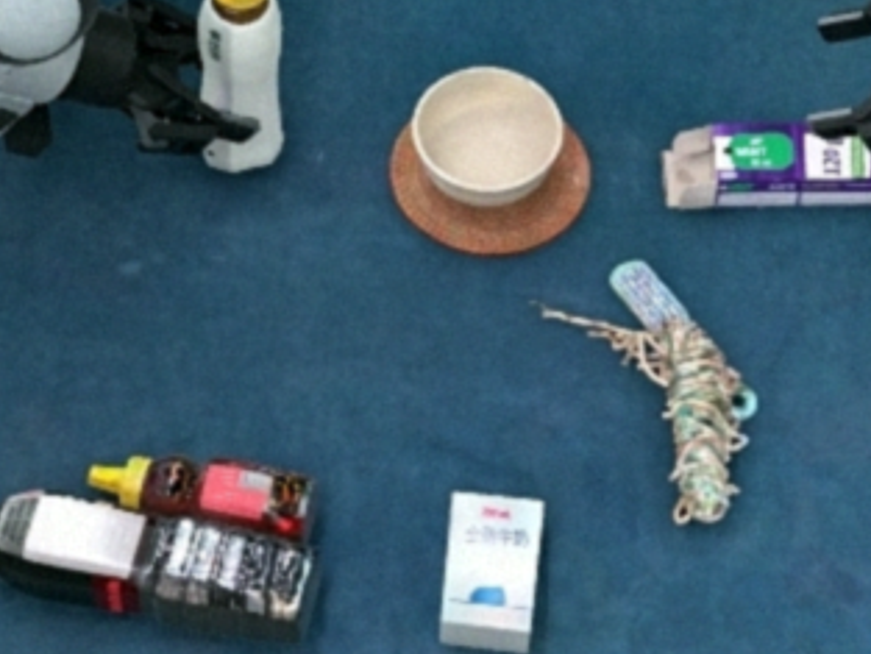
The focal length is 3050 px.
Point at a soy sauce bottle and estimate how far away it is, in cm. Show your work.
Position in the image: (151, 577)
Edge pixels: (130, 612), (151, 512)
Size in the image = √((151 - 130)² + (612 - 512)²) = 102 px
Physical size ≈ 7.3 cm
Distance from the camera = focal length · physical size / size in the image = 3050 · 7.3 / 102 = 218.3 cm
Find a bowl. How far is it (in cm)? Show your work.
Position in the image: (505, 112)
Edge pixels: (411, 136), (561, 136)
Size in the image = 561 - 411 = 150 px
Physical size ≈ 11.6 cm
Distance from the camera = focal length · physical size / size in the image = 3050 · 11.6 / 150 = 235.9 cm
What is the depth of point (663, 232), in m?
2.416
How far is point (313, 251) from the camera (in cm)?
236.8
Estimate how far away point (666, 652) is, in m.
2.231
